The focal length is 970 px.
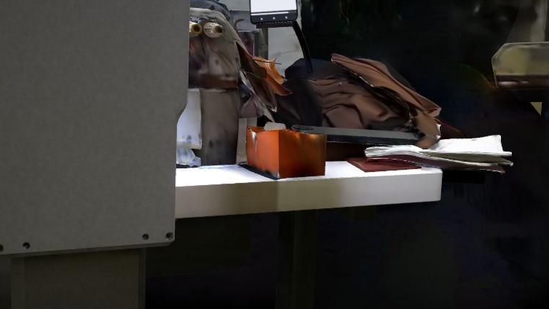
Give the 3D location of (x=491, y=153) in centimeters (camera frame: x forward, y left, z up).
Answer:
(123.5, -27.8, 0.1)

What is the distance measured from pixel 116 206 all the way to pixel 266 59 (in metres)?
0.76

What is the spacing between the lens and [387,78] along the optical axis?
1.42m

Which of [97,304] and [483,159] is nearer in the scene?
[97,304]

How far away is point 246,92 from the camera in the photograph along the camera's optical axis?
1.23 m

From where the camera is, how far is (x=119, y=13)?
822 millimetres

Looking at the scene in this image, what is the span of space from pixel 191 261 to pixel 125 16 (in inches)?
27.40

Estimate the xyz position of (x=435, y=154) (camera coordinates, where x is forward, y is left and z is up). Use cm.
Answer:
(126.4, -21.1, 0.0)

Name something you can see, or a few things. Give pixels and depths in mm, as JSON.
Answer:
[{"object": "orange box", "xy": [280, 145], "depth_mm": 1151}]

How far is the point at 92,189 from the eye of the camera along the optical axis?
2.751 feet

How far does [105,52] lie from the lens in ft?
2.70

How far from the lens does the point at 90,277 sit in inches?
34.22

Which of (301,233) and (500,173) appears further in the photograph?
(301,233)

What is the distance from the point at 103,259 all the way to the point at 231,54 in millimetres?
438

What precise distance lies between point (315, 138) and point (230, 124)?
0.13m

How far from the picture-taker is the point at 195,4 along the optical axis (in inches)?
54.73

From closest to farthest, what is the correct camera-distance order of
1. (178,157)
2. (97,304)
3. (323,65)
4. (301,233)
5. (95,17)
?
(95,17) → (97,304) → (178,157) → (301,233) → (323,65)

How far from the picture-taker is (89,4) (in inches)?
31.89
